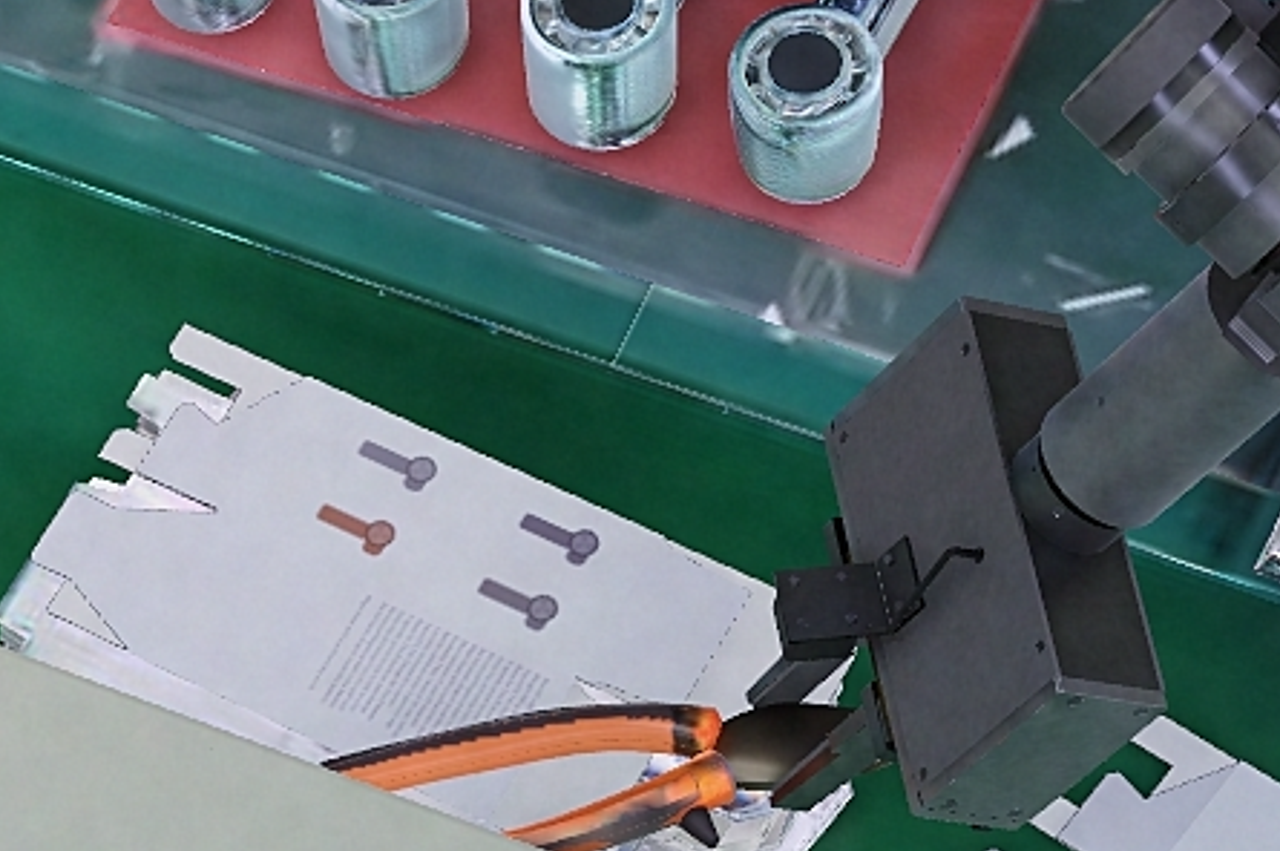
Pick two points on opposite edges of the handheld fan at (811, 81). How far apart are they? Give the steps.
True size: about 6.2 cm
Endpoints: (730, 57), (882, 103)
Size in pixels = sqrt((882 - 730)^2 + (103 - 57)^2) = 159 px
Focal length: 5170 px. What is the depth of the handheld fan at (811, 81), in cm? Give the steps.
Distance from the camera = focal length * true size / size in pixels = 5170 * 6.2 / 159 = 201.6 cm
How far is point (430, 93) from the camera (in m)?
2.11
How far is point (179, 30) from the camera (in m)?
2.14
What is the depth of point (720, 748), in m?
1.79
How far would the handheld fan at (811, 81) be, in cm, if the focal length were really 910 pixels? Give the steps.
Distance from the camera = focal length * true size / size in pixels = 910 * 6.2 / 159 = 35.5 cm
